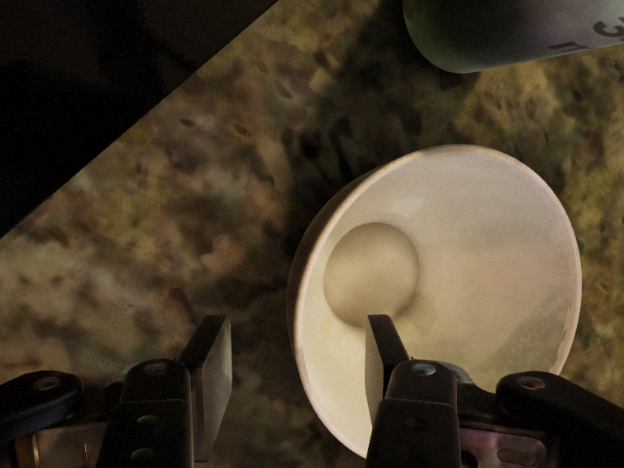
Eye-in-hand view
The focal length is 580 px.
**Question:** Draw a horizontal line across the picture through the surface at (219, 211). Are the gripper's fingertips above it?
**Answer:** No.

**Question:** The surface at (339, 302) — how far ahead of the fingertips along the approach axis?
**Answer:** Approximately 9 centimeters.

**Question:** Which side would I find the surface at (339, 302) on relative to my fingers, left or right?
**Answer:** Right.

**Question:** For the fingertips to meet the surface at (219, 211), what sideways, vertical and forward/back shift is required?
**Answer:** Left 3 centimeters, then up 3 centimeters, then forward 8 centimeters.

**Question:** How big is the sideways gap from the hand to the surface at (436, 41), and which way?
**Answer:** Right 5 centimeters.

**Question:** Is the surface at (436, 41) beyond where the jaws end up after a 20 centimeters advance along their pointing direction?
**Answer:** No.

